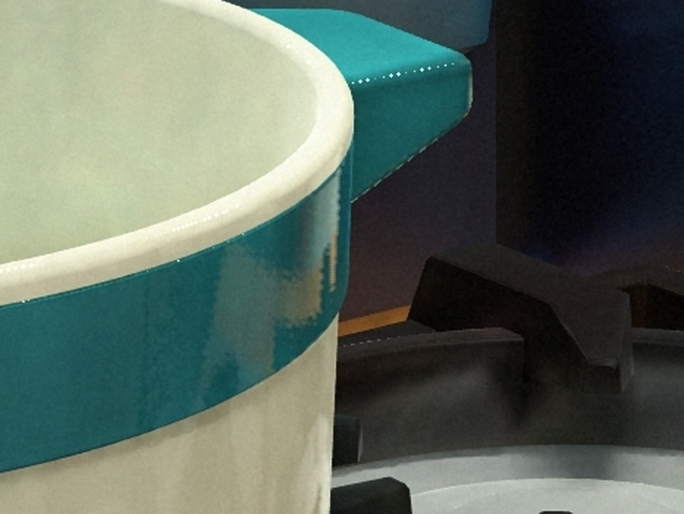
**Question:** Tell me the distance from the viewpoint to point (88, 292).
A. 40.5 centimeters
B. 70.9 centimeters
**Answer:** A

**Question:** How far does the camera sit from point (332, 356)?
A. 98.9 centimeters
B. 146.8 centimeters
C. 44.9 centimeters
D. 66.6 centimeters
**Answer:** C

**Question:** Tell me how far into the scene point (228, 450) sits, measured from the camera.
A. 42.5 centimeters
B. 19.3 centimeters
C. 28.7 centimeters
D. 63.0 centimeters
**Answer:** A

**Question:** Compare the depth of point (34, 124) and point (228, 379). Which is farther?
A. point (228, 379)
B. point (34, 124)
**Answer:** B

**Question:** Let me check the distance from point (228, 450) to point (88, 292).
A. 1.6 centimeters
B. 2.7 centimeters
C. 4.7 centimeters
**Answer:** B

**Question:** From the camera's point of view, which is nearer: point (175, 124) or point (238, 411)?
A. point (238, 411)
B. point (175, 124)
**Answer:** A

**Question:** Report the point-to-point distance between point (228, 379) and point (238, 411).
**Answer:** 0.5 centimeters

